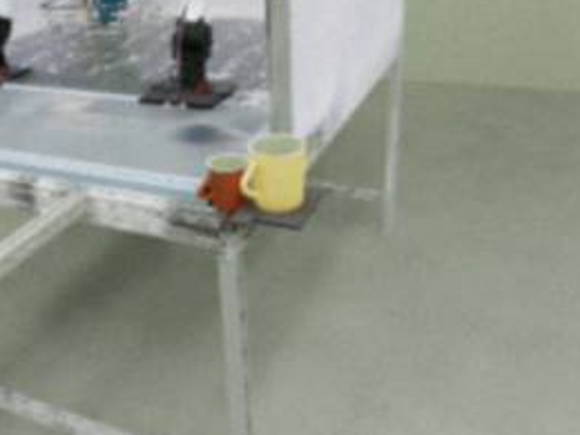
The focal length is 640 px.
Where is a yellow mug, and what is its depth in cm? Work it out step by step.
Pixel: (271, 159)
Opposite edges: (273, 133), (273, 211)
Size in the image = 211 - 133 = 78 px
Real size ≈ 12.3 cm
Distance from the camera = focal length × real size / size in the image = 640 × 12.3 / 78 = 100.9 cm
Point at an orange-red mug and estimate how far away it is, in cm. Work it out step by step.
Pixel: (221, 192)
Opposite edges: (221, 209), (224, 154)
Size in the image = √((224 - 221)² + (209 - 154)²) = 55 px
Real size ≈ 8.9 cm
Distance from the camera = focal length × real size / size in the image = 640 × 8.9 / 55 = 103.6 cm
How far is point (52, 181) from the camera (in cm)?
114.1
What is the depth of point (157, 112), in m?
1.40
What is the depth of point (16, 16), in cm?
223.9
